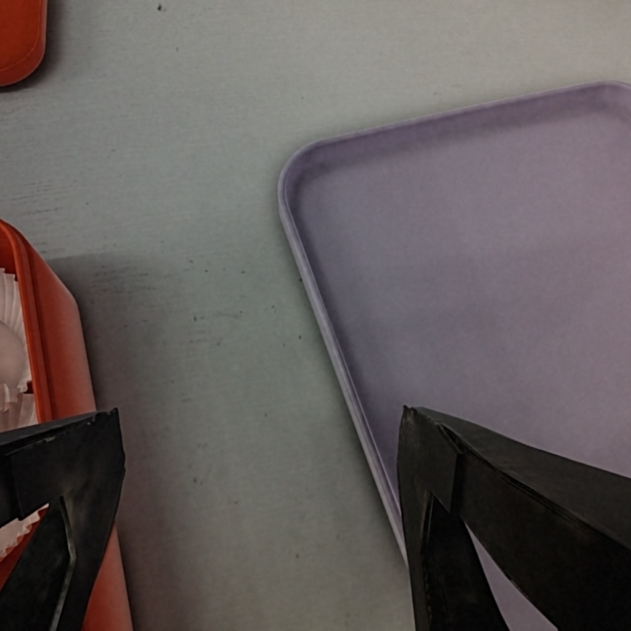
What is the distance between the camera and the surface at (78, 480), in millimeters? 81 millimeters
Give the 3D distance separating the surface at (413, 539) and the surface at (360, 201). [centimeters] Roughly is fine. 19 centimeters
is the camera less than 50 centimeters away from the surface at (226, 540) yes
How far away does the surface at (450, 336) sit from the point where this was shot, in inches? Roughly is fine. 9 inches
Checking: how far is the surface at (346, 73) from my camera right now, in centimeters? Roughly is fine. 28 centimeters
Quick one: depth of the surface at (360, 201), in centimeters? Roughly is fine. 25 centimeters
